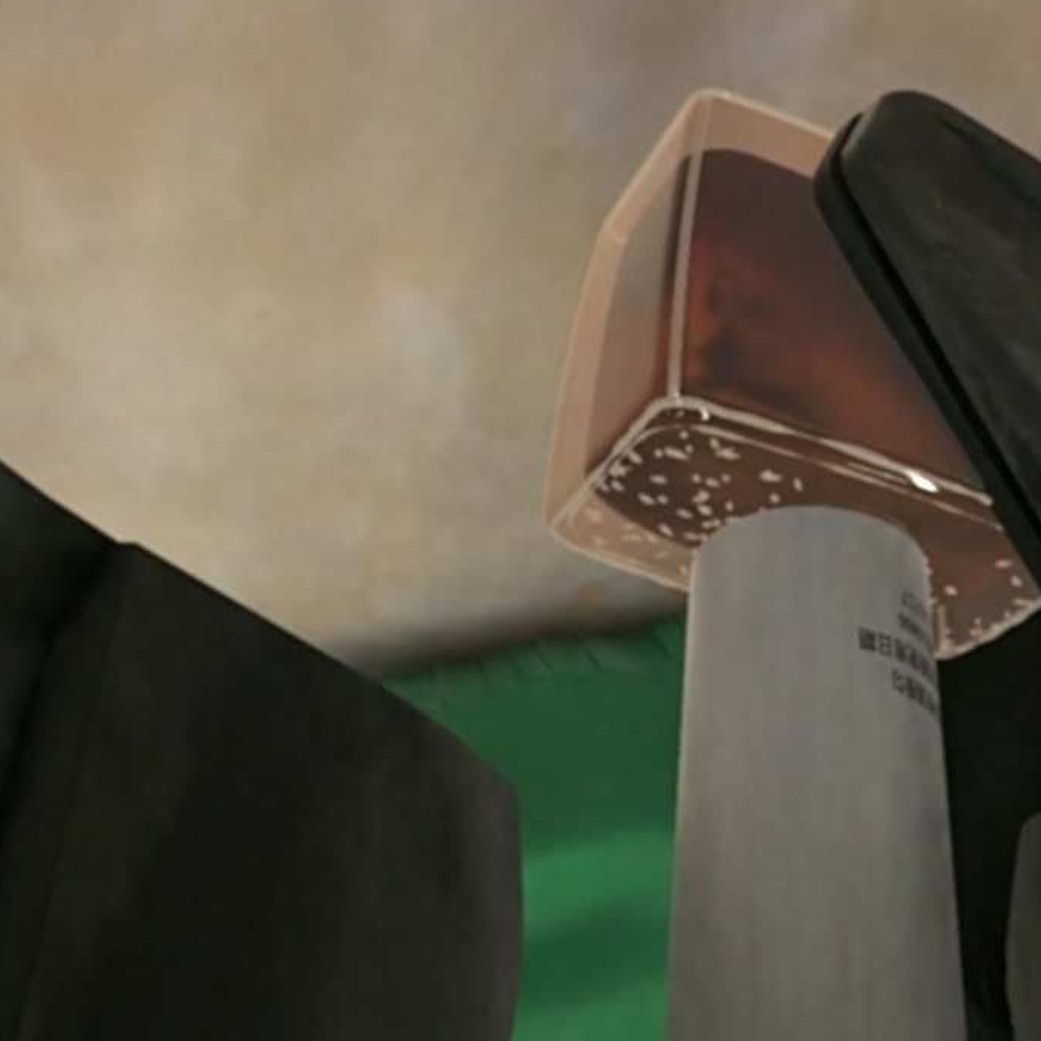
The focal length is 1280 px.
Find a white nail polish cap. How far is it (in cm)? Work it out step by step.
Location: (850, 850)
Endpoints: (676, 817), (947, 817)
Apparent span = 947 - 676 = 271 px
Real span ~ 1.5 cm
Depth = focal length * real span / apparent span = 1280 * 1.5 / 271 = 7.1 cm
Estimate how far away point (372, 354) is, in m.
0.191
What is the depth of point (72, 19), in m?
0.163
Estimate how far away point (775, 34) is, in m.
0.195
